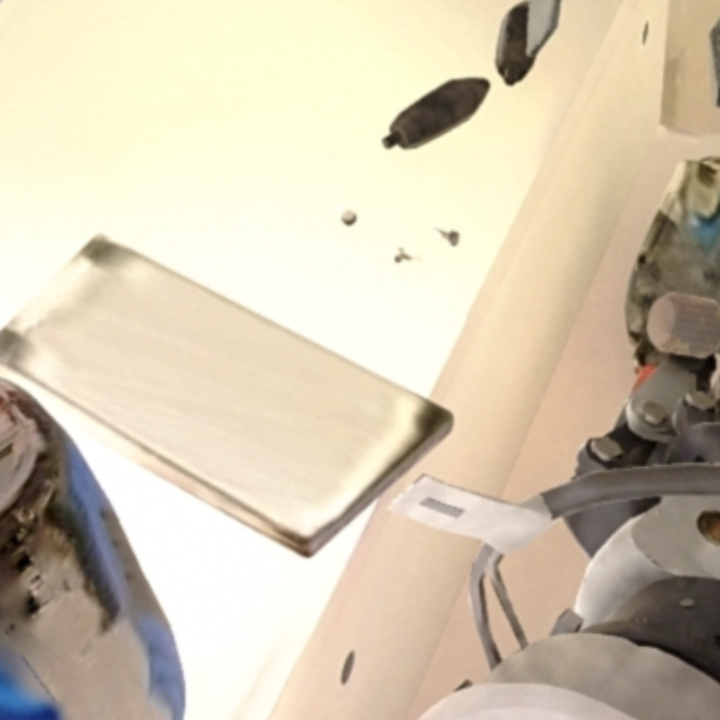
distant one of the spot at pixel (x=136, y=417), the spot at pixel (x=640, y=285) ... The spot at pixel (x=640, y=285).
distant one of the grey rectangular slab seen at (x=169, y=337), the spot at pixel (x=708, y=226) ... The spot at pixel (x=708, y=226).
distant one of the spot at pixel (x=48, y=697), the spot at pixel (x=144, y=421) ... The spot at pixel (x=144, y=421).
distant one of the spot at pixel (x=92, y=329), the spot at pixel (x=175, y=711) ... The spot at pixel (x=92, y=329).
